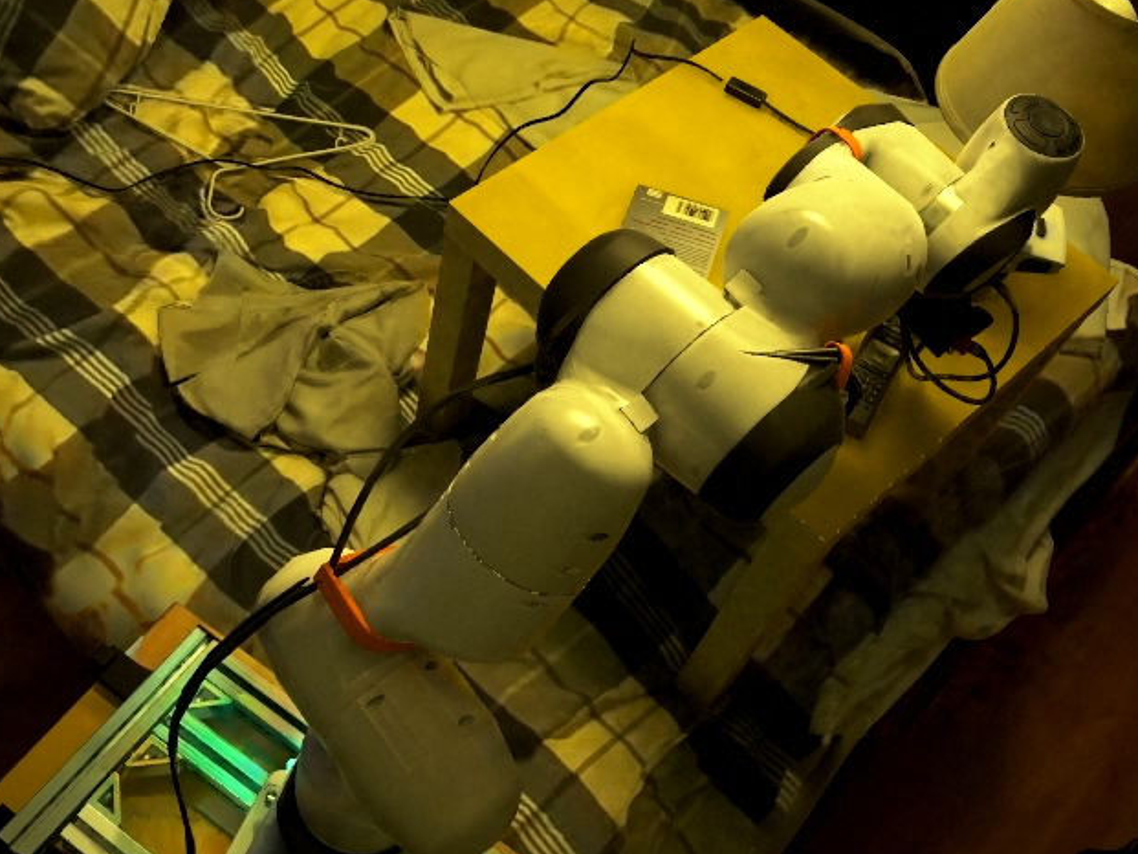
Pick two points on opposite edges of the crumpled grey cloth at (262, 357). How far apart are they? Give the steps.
Real span ≈ 32.1 cm
Edges: (159, 340), (393, 380)
Span in the image = √((393 - 159)² + (380 - 340)²) = 237 px
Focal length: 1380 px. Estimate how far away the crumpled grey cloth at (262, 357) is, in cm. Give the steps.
Depth = focal length · real span / span in the image = 1380 · 32.1 / 237 = 186.9 cm
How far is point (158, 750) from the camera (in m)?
1.331
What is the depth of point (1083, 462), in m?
2.061
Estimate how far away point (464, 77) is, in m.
2.208
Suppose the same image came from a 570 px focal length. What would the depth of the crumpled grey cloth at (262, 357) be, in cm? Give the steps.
Depth = focal length · real span / span in the image = 570 · 32.1 / 237 = 77.2 cm
